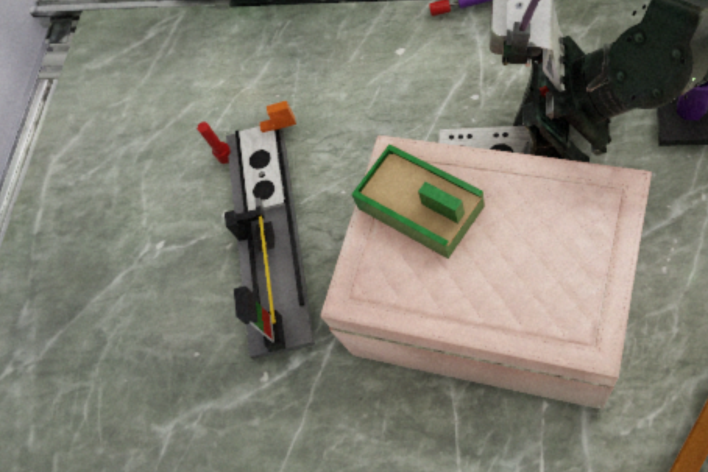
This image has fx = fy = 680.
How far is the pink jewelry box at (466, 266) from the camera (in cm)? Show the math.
Actual span ~ 22.7 cm
Edge pixels: (341, 247), (631, 293)
Apparent span = sqrt((631 - 341)**2 + (293 - 247)**2) = 294 px
Depth = focal length * actual span / apparent span = 680 * 22.7 / 294 = 52.5 cm
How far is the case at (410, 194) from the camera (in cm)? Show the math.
Actual span ~ 9.3 cm
Edge pixels: (369, 171), (469, 227)
Apparent span = sqrt((469 - 369)**2 + (227 - 171)**2) = 115 px
Depth = focal length * actual span / apparent span = 680 * 9.3 / 115 = 55.0 cm
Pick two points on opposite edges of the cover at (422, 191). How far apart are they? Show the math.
Actual span ~ 4.2 cm
Edge pixels: (407, 217), (433, 174)
Apparent span = sqrt((433 - 407)**2 + (217 - 174)**2) = 50 px
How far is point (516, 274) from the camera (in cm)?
52.2
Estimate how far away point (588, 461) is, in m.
0.57
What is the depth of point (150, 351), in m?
0.67
